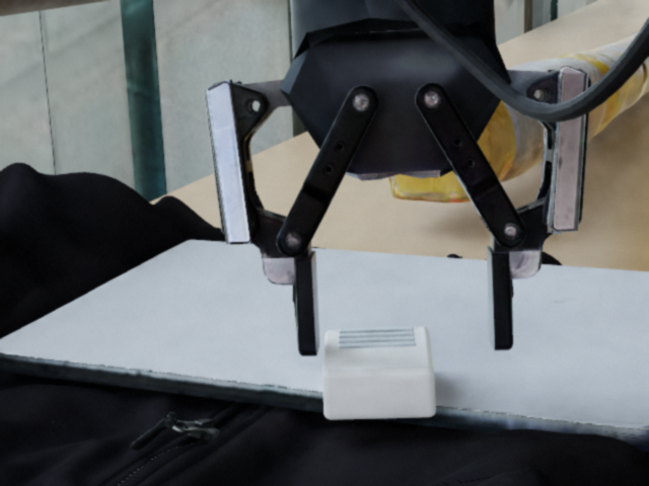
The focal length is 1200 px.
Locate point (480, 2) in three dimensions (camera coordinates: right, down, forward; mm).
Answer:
(55, -85, 425)

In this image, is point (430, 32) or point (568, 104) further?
point (430, 32)

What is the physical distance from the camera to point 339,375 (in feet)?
1.448

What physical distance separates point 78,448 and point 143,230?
0.884 ft

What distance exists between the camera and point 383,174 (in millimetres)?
444

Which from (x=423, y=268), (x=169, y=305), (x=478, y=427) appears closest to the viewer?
(x=478, y=427)

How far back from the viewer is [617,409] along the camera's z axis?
448 mm

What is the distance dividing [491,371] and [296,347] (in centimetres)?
8.8

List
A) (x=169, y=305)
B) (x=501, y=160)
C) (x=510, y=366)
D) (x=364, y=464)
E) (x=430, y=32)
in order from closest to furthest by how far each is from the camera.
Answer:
(x=430, y=32) → (x=364, y=464) → (x=510, y=366) → (x=169, y=305) → (x=501, y=160)

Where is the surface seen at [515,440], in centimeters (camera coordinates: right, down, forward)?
(6.3, 6.5, 39.6)

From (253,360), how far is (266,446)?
0.065 metres

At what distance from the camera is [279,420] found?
47.2 cm

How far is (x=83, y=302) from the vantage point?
0.604 metres

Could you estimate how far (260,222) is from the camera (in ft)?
1.477

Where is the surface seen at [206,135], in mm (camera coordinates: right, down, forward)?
(-126, -115, 1284)

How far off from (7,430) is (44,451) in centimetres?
1.7

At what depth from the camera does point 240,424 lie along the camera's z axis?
1.521 feet

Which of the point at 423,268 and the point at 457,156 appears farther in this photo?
the point at 423,268

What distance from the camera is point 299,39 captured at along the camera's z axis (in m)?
0.436

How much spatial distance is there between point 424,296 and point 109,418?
17.7cm

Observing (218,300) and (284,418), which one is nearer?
(284,418)

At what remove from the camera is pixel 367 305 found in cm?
57.9

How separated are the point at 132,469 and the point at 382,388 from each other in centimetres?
9.5
